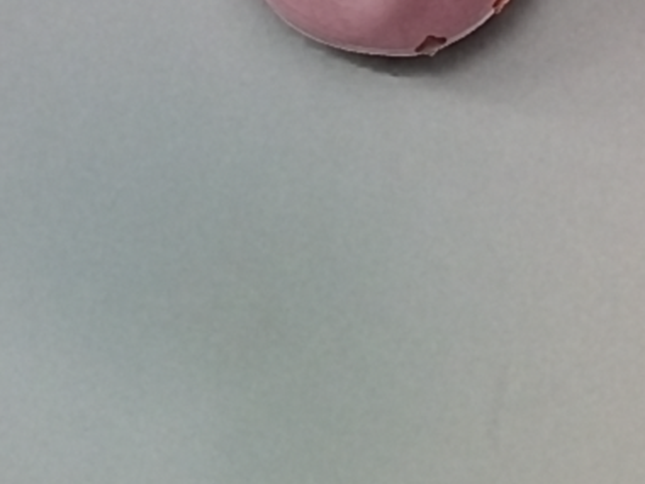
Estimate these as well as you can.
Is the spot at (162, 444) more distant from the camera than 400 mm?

Nope.

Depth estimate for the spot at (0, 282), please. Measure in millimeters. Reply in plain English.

I'd estimate 205 mm.

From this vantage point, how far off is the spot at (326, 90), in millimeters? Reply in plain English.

That's 218 mm.

